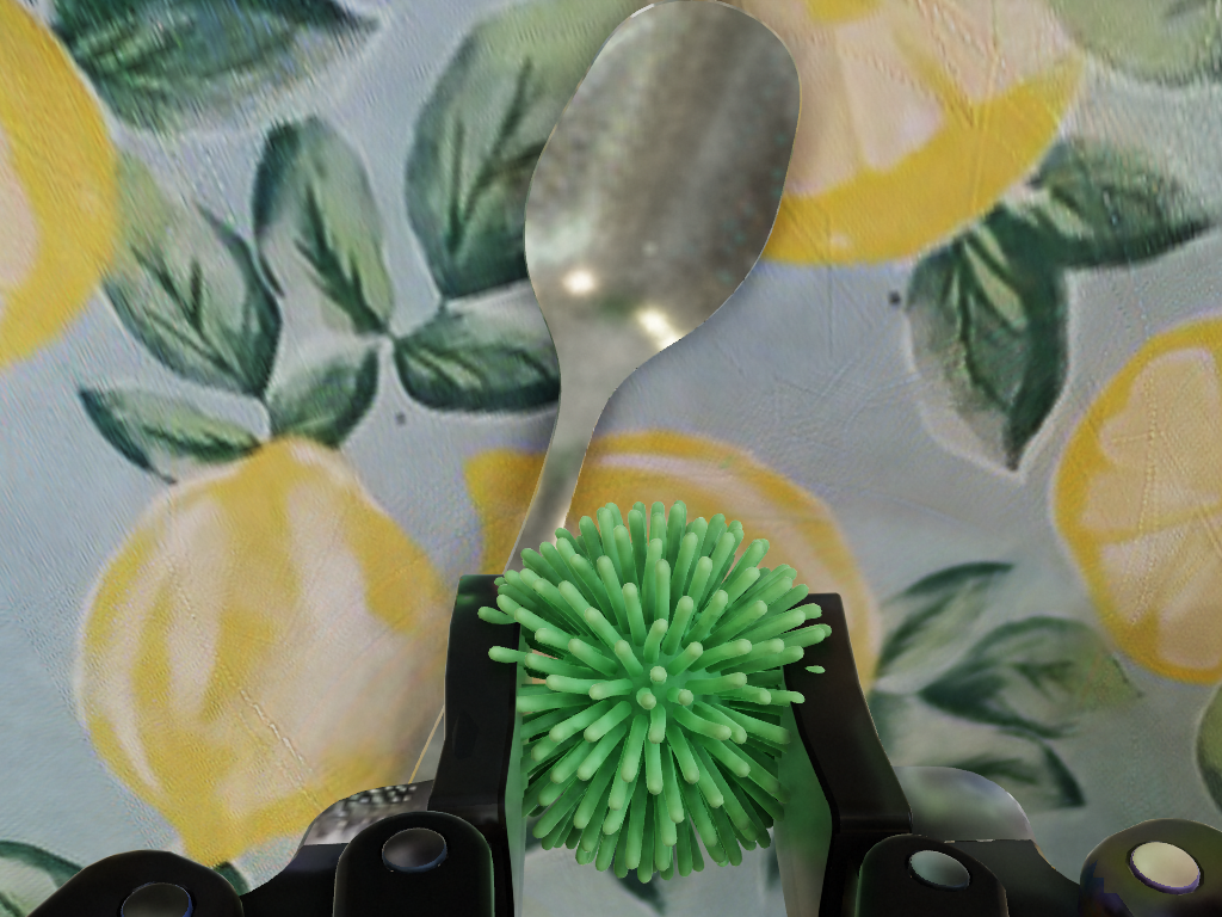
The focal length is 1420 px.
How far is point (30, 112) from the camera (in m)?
0.22
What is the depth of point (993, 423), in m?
0.24
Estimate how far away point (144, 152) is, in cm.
22.1
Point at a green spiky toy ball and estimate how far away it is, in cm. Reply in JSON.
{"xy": [683, 641], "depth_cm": 13.8}
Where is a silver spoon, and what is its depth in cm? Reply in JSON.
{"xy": [622, 248], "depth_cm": 22.6}
